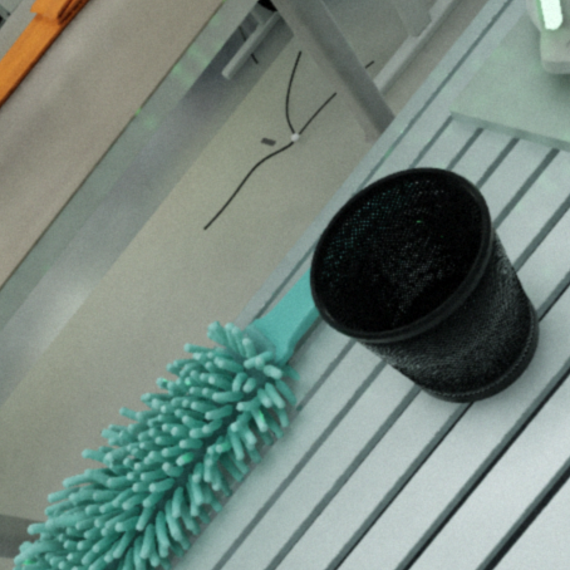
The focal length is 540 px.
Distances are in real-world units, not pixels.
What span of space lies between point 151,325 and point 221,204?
47.5 centimetres

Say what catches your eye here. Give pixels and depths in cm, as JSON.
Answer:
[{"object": "bin", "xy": [452, 359], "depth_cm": 23.9}, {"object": "teal duster", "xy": [188, 441], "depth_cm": 33.7}]

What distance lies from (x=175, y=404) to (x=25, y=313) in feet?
7.585

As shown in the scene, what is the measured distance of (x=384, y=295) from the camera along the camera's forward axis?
0.305m

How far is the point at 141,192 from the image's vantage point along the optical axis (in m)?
2.291

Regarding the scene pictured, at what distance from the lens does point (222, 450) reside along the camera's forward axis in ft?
1.085

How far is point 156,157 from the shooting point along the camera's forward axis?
7.744 feet

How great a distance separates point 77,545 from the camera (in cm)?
35.2

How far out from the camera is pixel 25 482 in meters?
1.796

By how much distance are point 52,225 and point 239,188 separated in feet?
4.933

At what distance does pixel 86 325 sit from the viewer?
2048mm

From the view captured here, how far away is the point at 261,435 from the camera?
351mm

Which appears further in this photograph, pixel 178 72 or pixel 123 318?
pixel 123 318

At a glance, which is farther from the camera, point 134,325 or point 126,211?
point 126,211

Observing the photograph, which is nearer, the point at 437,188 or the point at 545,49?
the point at 437,188

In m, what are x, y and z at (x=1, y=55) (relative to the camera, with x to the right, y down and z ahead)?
(-0.359, -0.289, 0.734)

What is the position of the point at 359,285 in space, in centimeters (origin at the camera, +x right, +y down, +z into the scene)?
(4.0, 0.1, 28.9)

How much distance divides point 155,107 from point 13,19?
0.562 meters
